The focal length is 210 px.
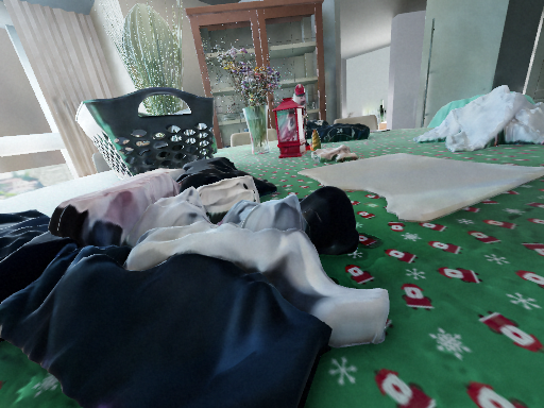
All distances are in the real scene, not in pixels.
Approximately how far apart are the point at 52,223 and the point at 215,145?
3.817ft

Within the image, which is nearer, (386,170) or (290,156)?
(386,170)

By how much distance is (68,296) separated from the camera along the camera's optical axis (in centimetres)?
12.3

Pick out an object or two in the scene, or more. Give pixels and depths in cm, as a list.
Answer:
- grey laundry basket (126, 124): 50.8 cm
- red lantern (286, 136): 73.2 cm
- pink rolled garment (102, 223): 16.8 cm
- flat white garment (447, 192): 26.3 cm
- light grey crumpled garment (268, 211): 14.4 cm

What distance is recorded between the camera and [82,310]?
0.393 ft

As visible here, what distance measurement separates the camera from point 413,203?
0.247 m

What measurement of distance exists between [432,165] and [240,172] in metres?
0.351

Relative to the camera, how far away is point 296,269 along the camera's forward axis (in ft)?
0.422

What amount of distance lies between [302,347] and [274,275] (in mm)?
42

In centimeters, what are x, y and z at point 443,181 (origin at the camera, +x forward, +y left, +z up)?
(30.5, -24.4, 3.3)

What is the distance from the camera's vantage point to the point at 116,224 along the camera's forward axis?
0.588 feet

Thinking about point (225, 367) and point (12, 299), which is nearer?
point (225, 367)

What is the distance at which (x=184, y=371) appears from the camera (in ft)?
0.331

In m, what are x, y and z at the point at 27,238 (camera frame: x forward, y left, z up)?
(0.194, 0.222, -0.031)

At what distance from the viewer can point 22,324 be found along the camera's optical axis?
0.129m

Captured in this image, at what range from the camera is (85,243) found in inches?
6.54

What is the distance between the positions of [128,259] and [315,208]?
0.155 meters

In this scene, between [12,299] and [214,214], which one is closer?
[12,299]
